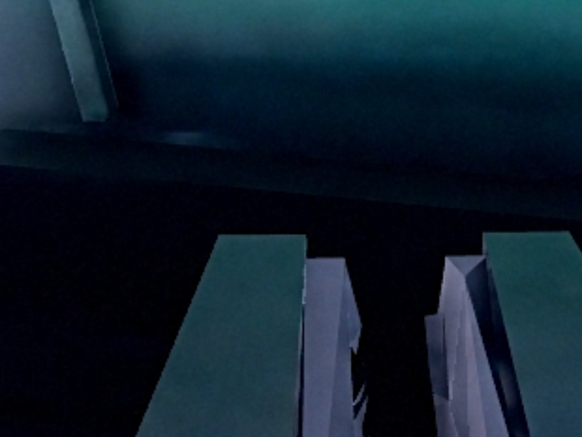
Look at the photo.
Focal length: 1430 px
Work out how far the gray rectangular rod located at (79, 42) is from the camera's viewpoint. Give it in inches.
9.4in
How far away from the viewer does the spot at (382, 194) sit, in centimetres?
23.3cm
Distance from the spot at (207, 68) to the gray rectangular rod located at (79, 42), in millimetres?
21mm
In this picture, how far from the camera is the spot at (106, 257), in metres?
0.186m
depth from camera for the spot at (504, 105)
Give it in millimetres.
236mm
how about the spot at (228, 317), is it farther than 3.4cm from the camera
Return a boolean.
true
